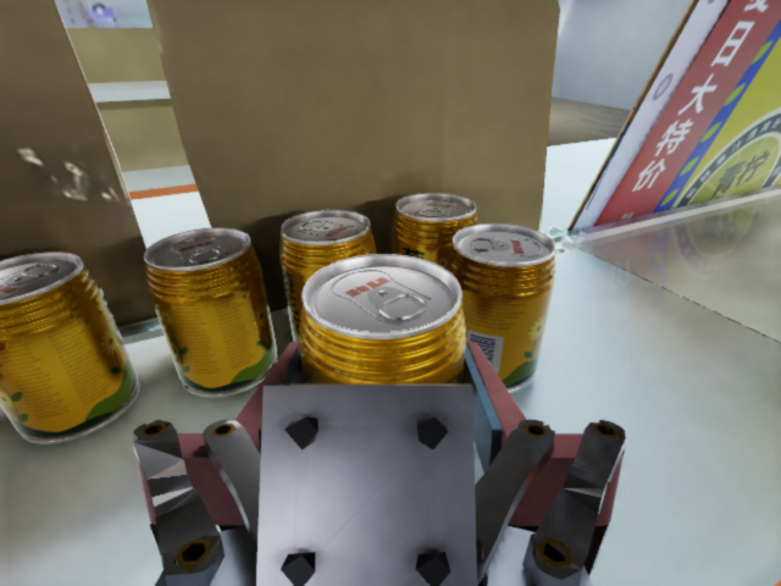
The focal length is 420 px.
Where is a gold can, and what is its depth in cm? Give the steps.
Location: (84, 386)
Opposite edges: (70, 253), (70, 440)
Size in the image = 440 − 253 = 187 px
Actual size ≈ 10.5 cm
Distance = focal length × actual size ÷ size in the image = 420 × 10.5 ÷ 187 = 23.6 cm
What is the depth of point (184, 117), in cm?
26.1
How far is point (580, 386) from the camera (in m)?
0.27
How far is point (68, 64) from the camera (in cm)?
22.9
